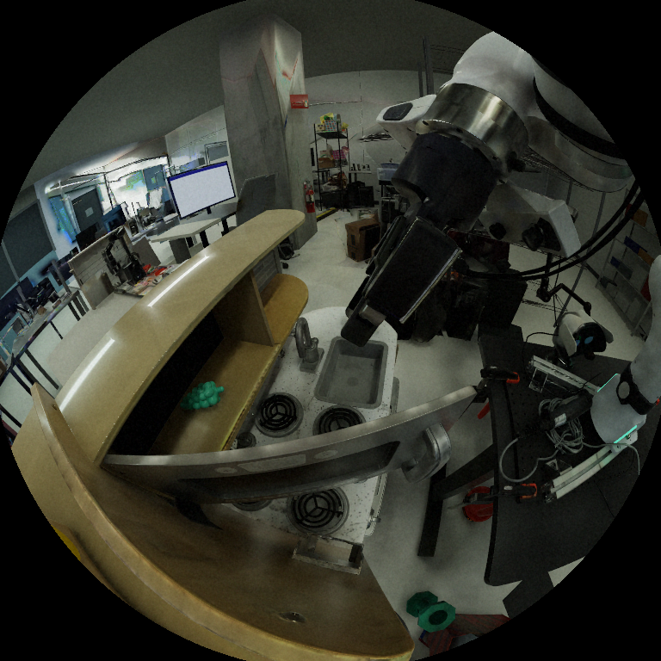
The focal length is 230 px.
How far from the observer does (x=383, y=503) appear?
81.0 cm

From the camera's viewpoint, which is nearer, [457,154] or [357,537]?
[457,154]

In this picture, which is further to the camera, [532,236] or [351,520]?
[351,520]

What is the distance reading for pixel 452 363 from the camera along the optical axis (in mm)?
1354

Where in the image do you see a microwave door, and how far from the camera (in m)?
(179,473), 0.128 m

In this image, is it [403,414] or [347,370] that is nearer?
[403,414]

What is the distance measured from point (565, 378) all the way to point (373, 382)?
1.851ft

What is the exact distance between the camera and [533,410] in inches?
13.96

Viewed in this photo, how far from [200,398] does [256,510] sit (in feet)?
1.01

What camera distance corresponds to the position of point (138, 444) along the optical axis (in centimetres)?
24.7

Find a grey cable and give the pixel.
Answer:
[561, 442]

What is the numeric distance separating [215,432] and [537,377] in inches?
26.03

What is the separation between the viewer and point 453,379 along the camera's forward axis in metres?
1.27

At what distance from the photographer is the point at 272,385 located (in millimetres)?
657

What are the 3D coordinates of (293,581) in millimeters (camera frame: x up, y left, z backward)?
(-162, 24, -88)

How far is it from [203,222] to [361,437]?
1969 millimetres

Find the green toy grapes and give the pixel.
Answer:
(206, 390)

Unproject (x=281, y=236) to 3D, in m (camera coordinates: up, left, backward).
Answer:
(0.161, 0.085, -0.374)

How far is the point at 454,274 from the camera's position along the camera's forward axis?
1230 millimetres

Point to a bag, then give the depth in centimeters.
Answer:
(430, 315), 128.6 centimeters

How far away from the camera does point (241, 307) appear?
37.9cm
